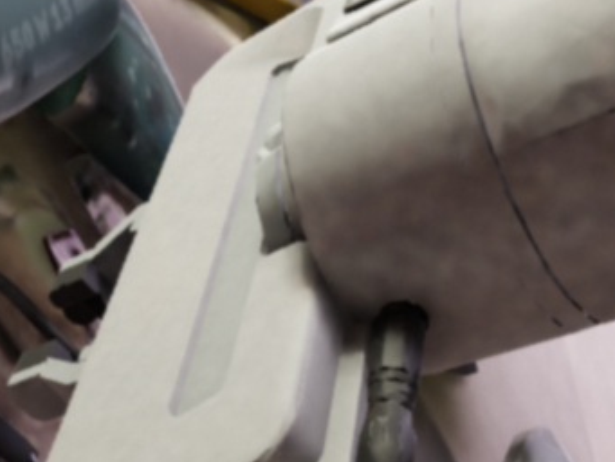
Next: the surface at (316, 452) or the surface at (610, 461), which is closer to the camera?
Answer:
The surface at (316, 452).
What's the length of the vector from the surface at (612, 177) to the surface at (316, 452), in millimetres?
Answer:
79 millimeters.
How much distance separates the camera from the surface at (455, 296), in millimetres?
Answer:
226 millimeters.
Please tell me the depth of the surface at (316, 210) as seen from the camera. Answer in millimetres.
Answer:
229 millimeters.
Estimate, in the real 3D scene, the distance from the surface at (316, 210) to the surface at (614, 150). Answer in millimetres.
Answer:
63 millimeters.
